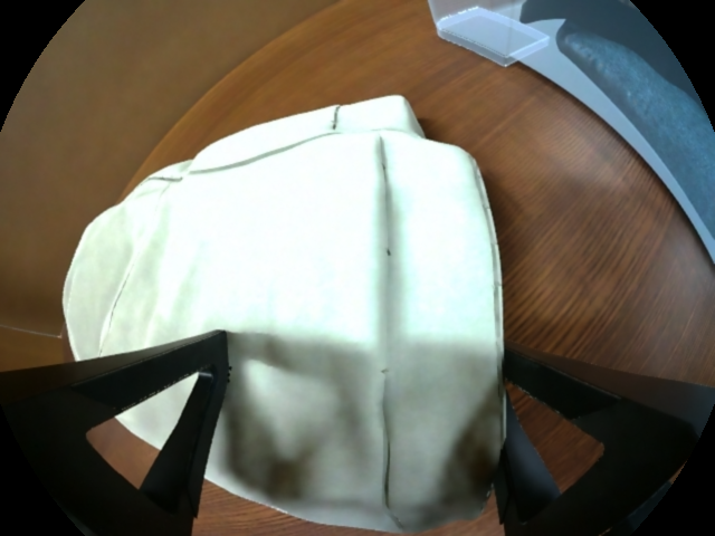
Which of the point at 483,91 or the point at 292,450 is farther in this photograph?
the point at 483,91

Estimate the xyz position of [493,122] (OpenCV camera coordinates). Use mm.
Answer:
(72, -78, 112)

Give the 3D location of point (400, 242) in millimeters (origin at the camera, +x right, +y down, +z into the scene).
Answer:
(12, -7, 74)

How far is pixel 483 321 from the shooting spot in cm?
6.2

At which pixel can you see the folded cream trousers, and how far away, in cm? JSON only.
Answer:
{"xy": [399, 277], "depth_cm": 7.2}

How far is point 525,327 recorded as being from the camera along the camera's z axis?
8.8 centimetres

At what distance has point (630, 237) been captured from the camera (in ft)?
0.253

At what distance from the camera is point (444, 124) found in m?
0.120

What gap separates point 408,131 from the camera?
0.294ft

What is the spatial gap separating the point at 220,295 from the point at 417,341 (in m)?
0.070

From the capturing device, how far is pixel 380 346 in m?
0.063

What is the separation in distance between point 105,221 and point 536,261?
0.277 metres

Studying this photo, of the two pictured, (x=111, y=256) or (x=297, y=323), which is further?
(x=111, y=256)

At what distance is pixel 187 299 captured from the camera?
0.328 ft

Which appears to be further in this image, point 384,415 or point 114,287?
point 114,287

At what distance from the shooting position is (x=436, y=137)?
0.120 meters

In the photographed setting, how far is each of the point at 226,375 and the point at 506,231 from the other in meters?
0.123

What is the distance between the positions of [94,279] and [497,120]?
29.5 centimetres
